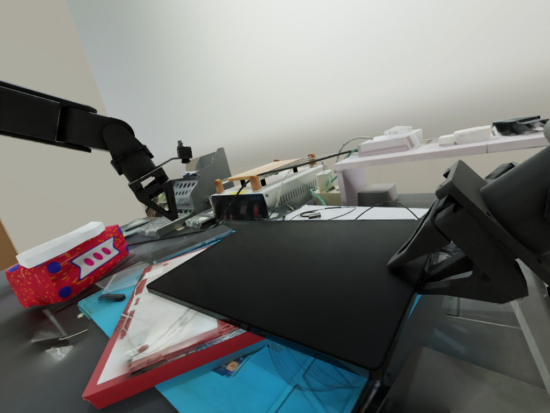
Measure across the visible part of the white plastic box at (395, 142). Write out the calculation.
Actual size: about 13.3 cm
Endpoints: (357, 149), (422, 138)
Apparent size = sqrt((422 - 357)^2 + (149 - 138)^2) = 66 px
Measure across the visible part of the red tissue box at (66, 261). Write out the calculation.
Actual size: about 10.1 cm
Endpoints: (56, 238), (80, 291)
Apparent size = sqrt((80 - 56)^2 + (291 - 238)^2) = 58 px
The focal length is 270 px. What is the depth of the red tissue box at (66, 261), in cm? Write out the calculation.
Depth = focal length * actual size / apparent size = 270 * 10.1 / 58 = 47.0 cm
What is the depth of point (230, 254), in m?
0.410
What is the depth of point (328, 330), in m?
0.206
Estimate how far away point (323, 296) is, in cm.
24.8
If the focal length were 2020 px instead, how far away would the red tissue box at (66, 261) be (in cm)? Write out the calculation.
Depth = focal length * actual size / apparent size = 2020 * 10.1 / 58 = 351.8 cm
